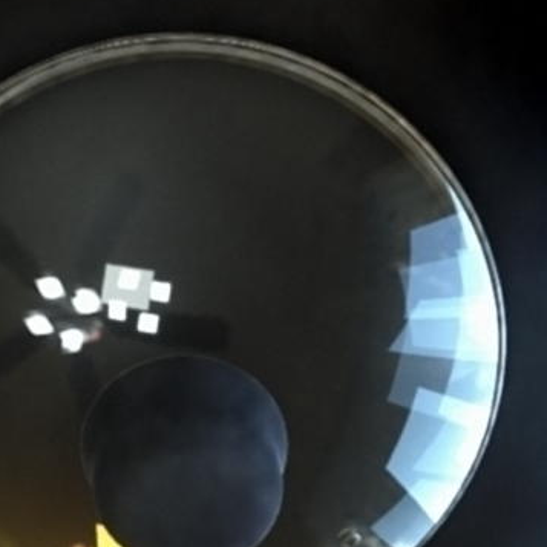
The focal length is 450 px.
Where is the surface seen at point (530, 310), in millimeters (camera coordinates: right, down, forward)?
(118, 9, 185)

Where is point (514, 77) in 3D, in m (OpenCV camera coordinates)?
(0.105, -0.090, 0.167)

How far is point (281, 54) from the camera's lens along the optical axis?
135mm

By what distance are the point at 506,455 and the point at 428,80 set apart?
0.577ft

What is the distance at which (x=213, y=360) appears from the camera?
0.409ft

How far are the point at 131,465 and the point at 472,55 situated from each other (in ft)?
0.632

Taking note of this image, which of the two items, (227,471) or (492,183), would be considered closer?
(227,471)

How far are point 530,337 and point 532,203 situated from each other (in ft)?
0.199

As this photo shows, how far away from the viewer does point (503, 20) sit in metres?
0.163

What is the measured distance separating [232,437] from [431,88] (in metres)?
0.146

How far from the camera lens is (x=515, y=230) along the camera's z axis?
0.177 metres

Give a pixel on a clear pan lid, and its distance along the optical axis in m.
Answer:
[190, 382], 0.114 m

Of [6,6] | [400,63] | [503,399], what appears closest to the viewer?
[6,6]

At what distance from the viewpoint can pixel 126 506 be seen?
9.4 cm

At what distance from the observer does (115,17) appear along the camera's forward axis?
0.133 metres

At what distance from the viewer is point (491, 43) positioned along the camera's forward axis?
16.3 cm

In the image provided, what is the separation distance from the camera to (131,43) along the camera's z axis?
12.5 cm

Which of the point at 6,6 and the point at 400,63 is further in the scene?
the point at 400,63
